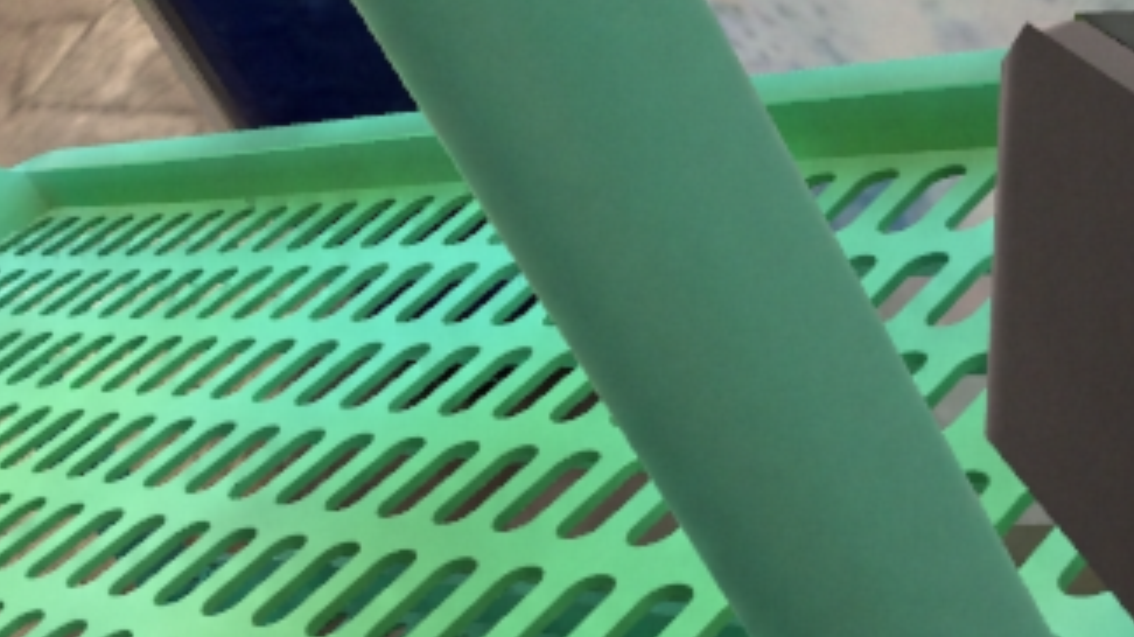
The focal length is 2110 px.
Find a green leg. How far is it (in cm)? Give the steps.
Location: (824, 418)
Endpoints: (567, 346), (811, 194)
Apparent size = √((811 − 567)² + (346 − 194)²) = 287 px
Physical size ≈ 2.3 cm
Depth = focal length × physical size ÷ apparent size = 2110 × 2.3 ÷ 287 = 16.9 cm
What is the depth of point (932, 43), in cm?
56.2
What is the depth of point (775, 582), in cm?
17.4
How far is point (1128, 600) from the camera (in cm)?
6.7
